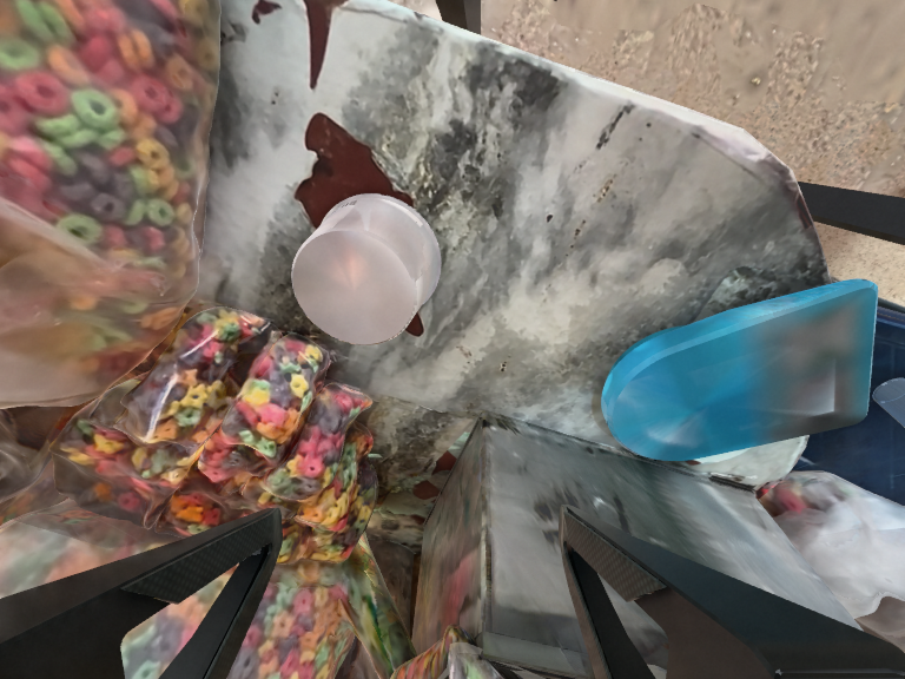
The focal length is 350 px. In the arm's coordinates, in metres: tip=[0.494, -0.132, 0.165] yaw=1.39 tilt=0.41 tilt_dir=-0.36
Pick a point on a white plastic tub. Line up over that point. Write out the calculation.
White plastic tub: at (358, 278)
Spot straight below the gripper: (458, 284)
Gap right in the image ~ -0.066 m
Gap up in the image ~ 0.032 m
Image right, in the arm's axes = (cos(yaw), sin(yaw)) = (cos(1.39), sin(1.39)) = (0.180, 0.984)
Image up, in the arm's axes = (-sin(yaw), cos(yaw)) = (-0.984, 0.180)
Move = gap right * image right + gap up * image up = -0.066 * (0.180, 0.984) + 0.032 * (-0.984, 0.180) = (-0.043, -0.059) m
Goal = tip + move = (0.494, -0.132) + (-0.043, -0.059) = (0.451, -0.191) m
Length of the move = sqrt((-0.043)**2 + (-0.059)**2) = 0.073 m
Lined up already (within 0.02 m)? 0.073 >= 0.02, so no
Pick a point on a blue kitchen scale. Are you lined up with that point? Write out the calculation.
Blue kitchen scale: at (739, 370)
Spot straight below the gripper: (458, 284)
Gap right in the image ~ 0.238 m
Gap up in the image ~ -0.054 m
Image right, in the arm's axes = (cos(yaw), sin(yaw)) = (cos(1.39), sin(1.39)) = (0.180, 0.984)
Image up, in the arm's axes = (-sin(yaw), cos(yaw)) = (-0.984, 0.180)
Move = gap right * image right + gap up * image up = 0.238 * (0.180, 0.984) + (-0.054) * (-0.984, 0.180) = (0.096, 0.224) m
Goal = tip + move = (0.494, -0.132) + (0.096, 0.224) = (0.590, 0.092) m
Length of the move = sqrt(0.096**2 + 0.224**2) = 0.244 m
Lined up (within 0.02 m)? 0.244 >= 0.02, so no
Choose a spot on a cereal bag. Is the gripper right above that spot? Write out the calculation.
Cereal bag: at (223, 374)
Spot straight below the gripper: (458, 284)
Gap right in the image ~ -0.206 m
Gap up in the image ~ -0.066 m
Image right, in the arm's axes = (cos(yaw), sin(yaw)) = (cos(1.39), sin(1.39)) = (0.180, 0.984)
Image up, in the arm's axes = (-sin(yaw), cos(yaw)) = (-0.984, 0.180)
Move = gap right * image right + gap up * image up = -0.206 * (0.180, 0.984) + (-0.066) * (-0.984, 0.180) = (0.028, -0.215) m
Goal = tip + move = (0.494, -0.132) + (0.028, -0.215) = (0.522, -0.347) m
Length of the move = sqrt(0.028**2 + (-0.215)**2) = 0.217 m
Lined up (within 0.02 m)? 0.217 >= 0.02, so no
